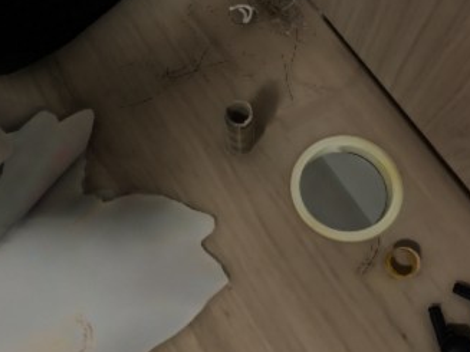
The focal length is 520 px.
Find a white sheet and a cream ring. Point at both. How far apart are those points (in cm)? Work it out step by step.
White sheet: at (29, 342), depth ≈ 34.3 cm
Cream ring: at (347, 144), depth ≈ 35.5 cm
Gap across the image ≈ 25.3 cm
Depth gap = 35.5 - 34.3 = 1.2 cm
Total distance = √(gap across the image² + depth gap²) = √(25.3² + 1.2²) = 25.3 cm
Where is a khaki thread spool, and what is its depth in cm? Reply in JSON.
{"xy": [242, 127], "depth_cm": 30.9}
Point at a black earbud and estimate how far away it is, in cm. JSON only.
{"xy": [450, 346], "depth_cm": 30.0}
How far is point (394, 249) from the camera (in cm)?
32.1
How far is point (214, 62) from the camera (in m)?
0.387
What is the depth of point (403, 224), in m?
0.335
